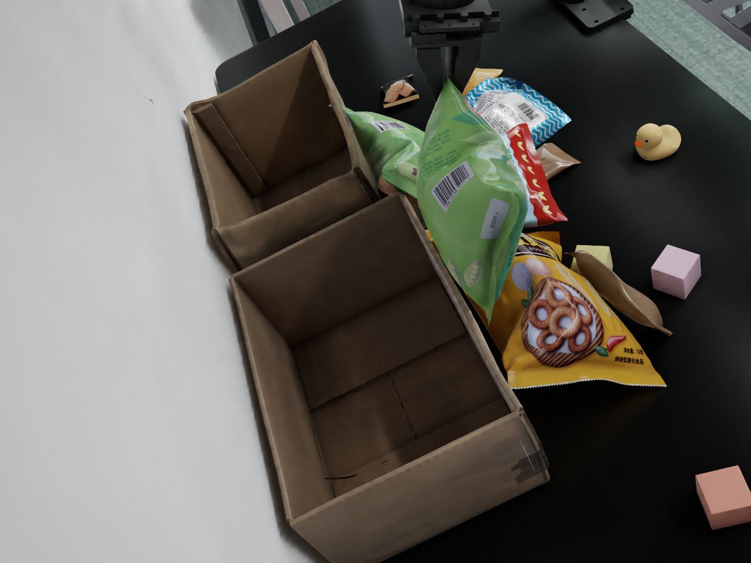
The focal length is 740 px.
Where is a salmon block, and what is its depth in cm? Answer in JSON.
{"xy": [718, 493], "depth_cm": 59.9}
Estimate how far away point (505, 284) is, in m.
0.724
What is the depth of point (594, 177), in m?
0.902
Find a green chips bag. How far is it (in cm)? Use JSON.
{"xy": [484, 186], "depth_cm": 55.0}
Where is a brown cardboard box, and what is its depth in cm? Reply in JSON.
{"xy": [399, 360], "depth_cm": 83.0}
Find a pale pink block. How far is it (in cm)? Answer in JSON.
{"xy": [676, 267], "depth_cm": 74.2}
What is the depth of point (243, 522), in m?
0.550
